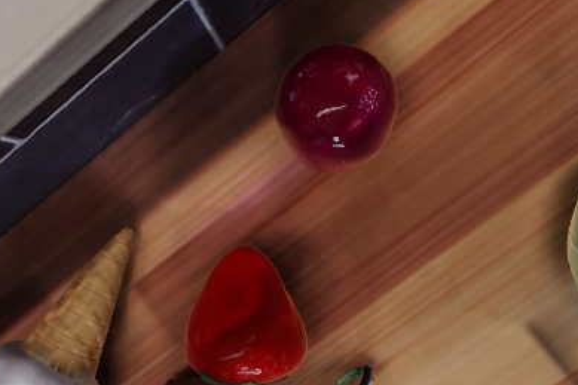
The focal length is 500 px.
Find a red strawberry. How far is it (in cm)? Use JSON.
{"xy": [259, 326], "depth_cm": 15.2}
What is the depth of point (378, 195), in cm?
18.2
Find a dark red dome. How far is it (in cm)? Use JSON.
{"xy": [346, 95], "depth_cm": 14.4}
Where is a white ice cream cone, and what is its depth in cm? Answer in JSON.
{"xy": [61, 375], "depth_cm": 16.7}
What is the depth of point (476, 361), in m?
0.178
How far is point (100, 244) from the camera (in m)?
0.197
